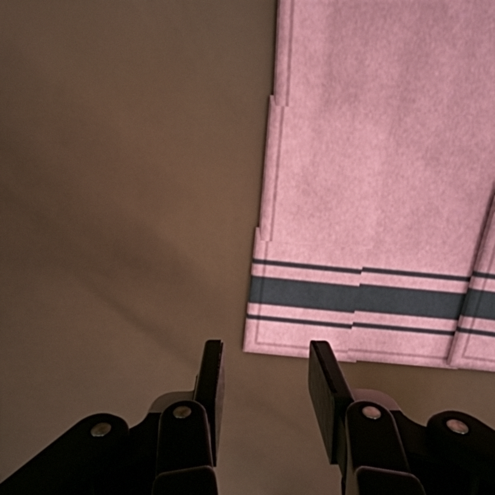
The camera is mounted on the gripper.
Measured at the fingertips, my distance to pixel (220,135) is 14 cm.
The end effector reaches pixel (386,89) with its fingertips after moving 7 cm to the right, 12 cm up and 9 cm forward.
The separation between the fingertips and pixel (302,297) measures 9 cm.
